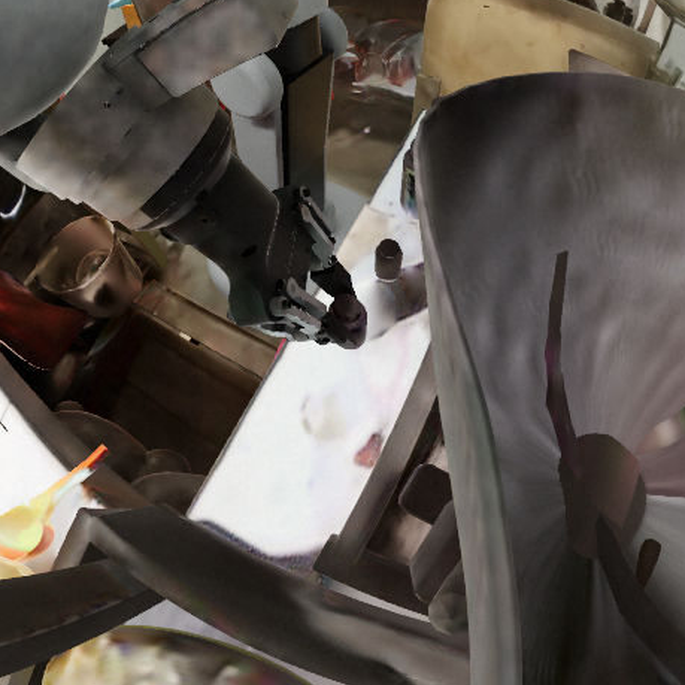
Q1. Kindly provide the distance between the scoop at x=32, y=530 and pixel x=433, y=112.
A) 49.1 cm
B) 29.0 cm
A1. A)

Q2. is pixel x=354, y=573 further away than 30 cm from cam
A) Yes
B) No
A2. B)

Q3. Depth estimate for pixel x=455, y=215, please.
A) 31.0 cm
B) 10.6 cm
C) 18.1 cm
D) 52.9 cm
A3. B)

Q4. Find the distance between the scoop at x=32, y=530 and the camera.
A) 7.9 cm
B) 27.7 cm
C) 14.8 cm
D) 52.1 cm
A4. B)

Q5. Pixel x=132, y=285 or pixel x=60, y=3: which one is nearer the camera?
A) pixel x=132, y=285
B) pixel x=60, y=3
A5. B)

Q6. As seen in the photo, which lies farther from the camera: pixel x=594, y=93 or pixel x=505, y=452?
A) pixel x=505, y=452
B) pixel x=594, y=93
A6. A)

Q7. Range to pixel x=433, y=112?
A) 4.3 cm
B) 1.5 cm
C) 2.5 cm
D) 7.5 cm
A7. D)

